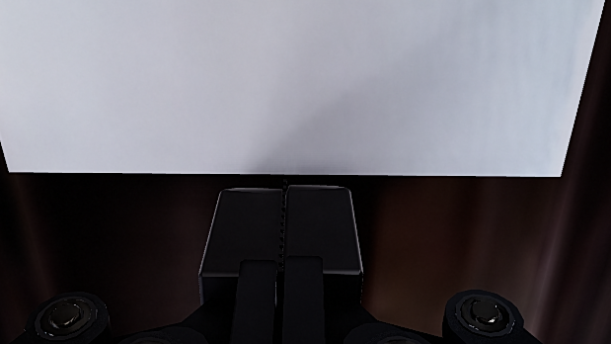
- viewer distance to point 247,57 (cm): 7.3
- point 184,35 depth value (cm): 7.1
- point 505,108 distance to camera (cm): 7.6
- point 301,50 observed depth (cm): 7.2
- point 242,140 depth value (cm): 7.9
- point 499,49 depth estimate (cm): 7.2
